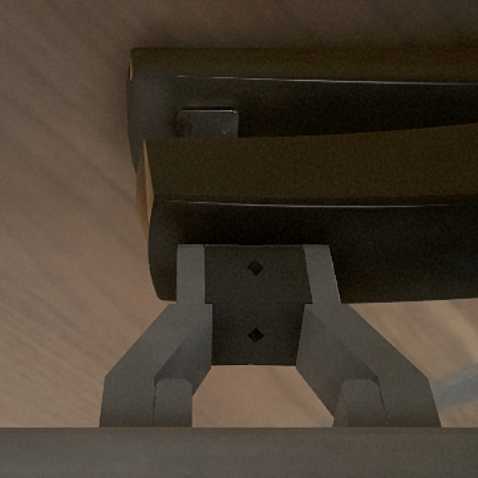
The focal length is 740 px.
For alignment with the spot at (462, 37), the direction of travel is right.
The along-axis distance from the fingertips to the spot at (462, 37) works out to five centimetres.
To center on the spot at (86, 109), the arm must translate left.
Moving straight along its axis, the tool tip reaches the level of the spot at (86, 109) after five centimetres.
